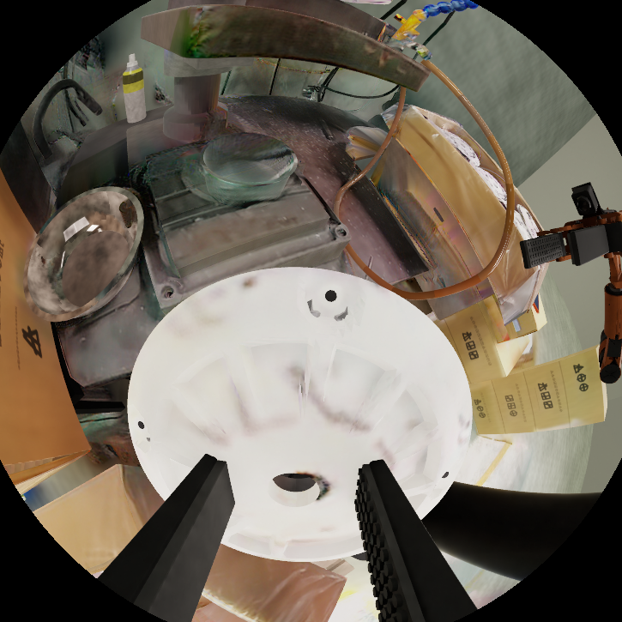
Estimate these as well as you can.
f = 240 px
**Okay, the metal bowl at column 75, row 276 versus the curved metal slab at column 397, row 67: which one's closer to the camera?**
The curved metal slab

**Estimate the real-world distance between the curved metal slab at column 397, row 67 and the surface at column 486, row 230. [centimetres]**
32.2 centimetres

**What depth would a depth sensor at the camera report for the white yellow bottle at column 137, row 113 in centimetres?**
36.8 centimetres

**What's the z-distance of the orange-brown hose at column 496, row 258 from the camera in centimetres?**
20.1 centimetres

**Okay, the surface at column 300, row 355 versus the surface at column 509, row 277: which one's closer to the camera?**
The surface at column 300, row 355

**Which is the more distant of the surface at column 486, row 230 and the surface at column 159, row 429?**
The surface at column 486, row 230

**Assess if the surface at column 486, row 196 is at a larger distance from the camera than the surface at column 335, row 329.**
Yes

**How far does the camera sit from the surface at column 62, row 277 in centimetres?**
22.8 centimetres

